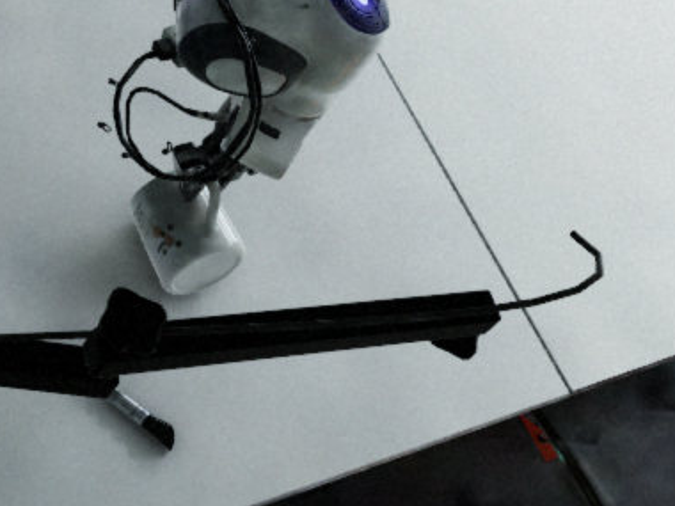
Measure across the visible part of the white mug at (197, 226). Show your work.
Actual size ~ 9.2 cm
Endpoints: (146, 247), (227, 214)
Apparent size = sqrt((227 - 146)**2 + (247 - 214)**2) = 87 px
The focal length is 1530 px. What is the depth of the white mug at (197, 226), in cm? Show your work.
Depth = focal length * actual size / apparent size = 1530 * 9.2 / 87 = 161.8 cm
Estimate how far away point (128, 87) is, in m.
1.767
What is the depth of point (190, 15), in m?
1.303
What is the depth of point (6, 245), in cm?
159.2
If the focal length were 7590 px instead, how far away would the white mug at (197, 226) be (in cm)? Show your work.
Depth = focal length * actual size / apparent size = 7590 * 9.2 / 87 = 802.6 cm
